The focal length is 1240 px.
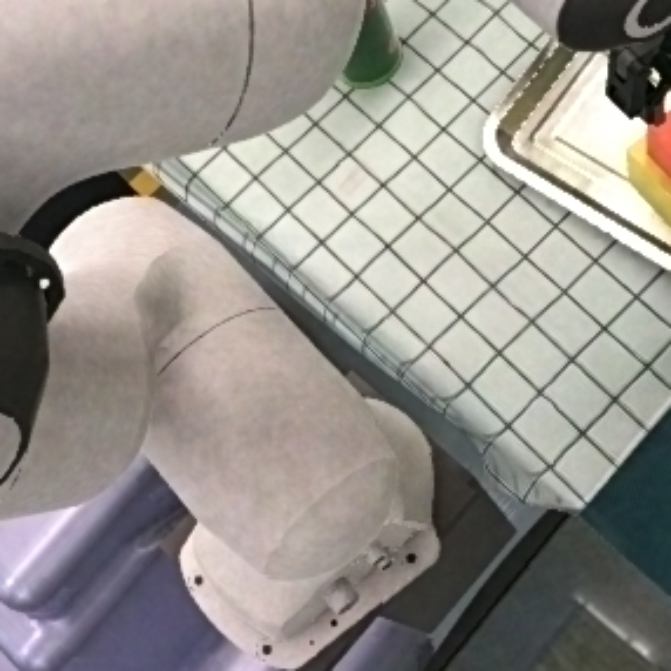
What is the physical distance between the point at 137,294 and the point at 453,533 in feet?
1.84

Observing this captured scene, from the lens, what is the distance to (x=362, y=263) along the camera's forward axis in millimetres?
1088

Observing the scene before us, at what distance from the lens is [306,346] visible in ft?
2.25

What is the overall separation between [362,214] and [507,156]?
0.14m

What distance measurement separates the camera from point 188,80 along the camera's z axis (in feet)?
1.28

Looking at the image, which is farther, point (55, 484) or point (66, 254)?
point (66, 254)

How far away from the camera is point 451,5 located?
3.751 feet

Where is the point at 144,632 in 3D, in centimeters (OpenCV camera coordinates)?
(-18.2, 28.4, 122.7)

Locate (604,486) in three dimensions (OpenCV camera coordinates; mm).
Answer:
(214, 120, 988)

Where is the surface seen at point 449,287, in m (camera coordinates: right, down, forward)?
(0.098, -0.041, 1.062)

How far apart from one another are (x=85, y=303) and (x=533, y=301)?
1.789ft

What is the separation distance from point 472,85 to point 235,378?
21.79 inches

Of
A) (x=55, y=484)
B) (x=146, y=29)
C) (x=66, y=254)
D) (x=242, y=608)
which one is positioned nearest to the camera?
(x=146, y=29)

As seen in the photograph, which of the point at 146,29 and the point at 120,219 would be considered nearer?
the point at 146,29

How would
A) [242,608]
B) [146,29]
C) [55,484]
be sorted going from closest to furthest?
[146,29] → [55,484] → [242,608]

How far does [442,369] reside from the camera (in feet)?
3.42

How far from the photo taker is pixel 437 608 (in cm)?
125.6

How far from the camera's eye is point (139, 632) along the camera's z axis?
47.93 inches

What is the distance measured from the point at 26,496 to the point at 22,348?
0.18 meters

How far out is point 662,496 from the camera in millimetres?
974

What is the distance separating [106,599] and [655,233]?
1.883 ft

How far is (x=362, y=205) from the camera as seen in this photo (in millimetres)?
1105
